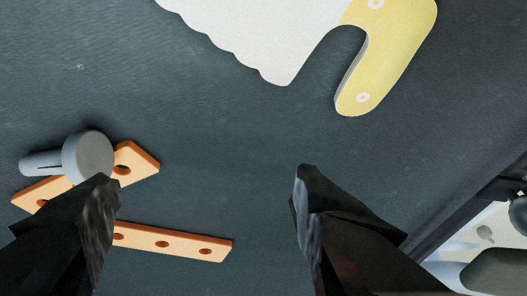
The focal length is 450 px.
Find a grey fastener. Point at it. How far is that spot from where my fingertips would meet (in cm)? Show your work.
Where the fingertips would meet: pixel (205, 181), depth ≈ 13.6 cm
Grey fastener: pixel (96, 150), depth ≈ 25.1 cm
Forward = object depth - fingertip depth = 25.1 - 13.6 = 11.5 cm
Right of the fingertips ≈ -6.8 cm
Down from the fingertips ≈ -0.6 cm
Distance = √(forward² + right² + down²) = √(11.5² + (-6.8)² + (-0.6)²) = 13.4 cm
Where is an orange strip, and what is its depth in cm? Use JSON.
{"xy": [183, 247], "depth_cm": 35.7}
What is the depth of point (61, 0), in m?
0.195
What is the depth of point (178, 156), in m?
0.279
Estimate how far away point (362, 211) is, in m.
0.105
